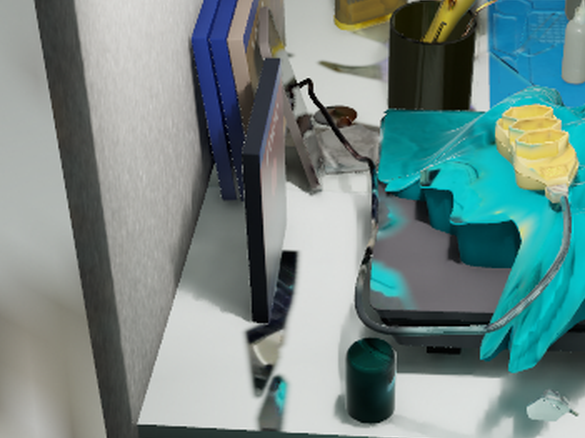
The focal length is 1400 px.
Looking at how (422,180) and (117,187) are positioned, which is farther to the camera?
(422,180)

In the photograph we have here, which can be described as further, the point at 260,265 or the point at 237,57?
the point at 237,57

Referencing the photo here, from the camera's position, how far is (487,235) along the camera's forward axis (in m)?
1.059

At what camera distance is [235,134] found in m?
1.226

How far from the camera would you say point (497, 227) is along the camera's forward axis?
105.2 cm

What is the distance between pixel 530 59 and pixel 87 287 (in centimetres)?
69.3

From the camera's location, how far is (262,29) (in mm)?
1210

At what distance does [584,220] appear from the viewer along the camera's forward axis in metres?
1.035

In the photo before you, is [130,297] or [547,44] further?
[547,44]

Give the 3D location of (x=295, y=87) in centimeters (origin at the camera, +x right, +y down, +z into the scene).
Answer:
(0.3, -11.9, 127.6)

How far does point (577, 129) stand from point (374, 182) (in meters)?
0.170

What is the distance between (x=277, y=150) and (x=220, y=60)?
3.82 inches

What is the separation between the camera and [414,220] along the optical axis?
113.4 centimetres

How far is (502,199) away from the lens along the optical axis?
1067mm

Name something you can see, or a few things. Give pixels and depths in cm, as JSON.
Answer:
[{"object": "yellow gadget", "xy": [550, 155], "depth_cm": 106.4}, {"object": "thin blue-edged box", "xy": [227, 172], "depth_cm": 125.3}, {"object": "dark green jar", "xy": [362, 372], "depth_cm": 101.8}, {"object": "game case", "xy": [260, 247], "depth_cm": 109.2}]

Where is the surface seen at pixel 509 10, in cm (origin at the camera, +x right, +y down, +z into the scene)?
(23.4, -22.5, 152.6)

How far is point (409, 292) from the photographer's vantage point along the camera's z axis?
1064 millimetres
